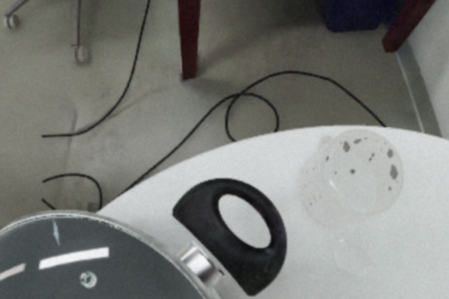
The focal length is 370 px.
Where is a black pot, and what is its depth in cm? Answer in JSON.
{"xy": [215, 232], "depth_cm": 23.2}
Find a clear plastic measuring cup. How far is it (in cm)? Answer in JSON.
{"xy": [360, 172], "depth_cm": 26.3}
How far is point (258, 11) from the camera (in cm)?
120.2
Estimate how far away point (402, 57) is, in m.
1.16
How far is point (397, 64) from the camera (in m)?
1.19
